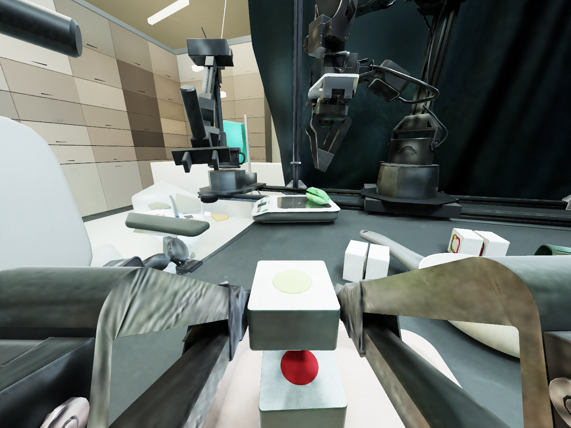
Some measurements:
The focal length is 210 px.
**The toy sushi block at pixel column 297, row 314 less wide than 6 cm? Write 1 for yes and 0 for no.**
1

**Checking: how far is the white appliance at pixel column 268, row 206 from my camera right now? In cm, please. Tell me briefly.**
Roughly 43.3 cm.

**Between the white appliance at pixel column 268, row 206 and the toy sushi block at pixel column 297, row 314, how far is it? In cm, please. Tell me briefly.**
Close to 35.9 cm.

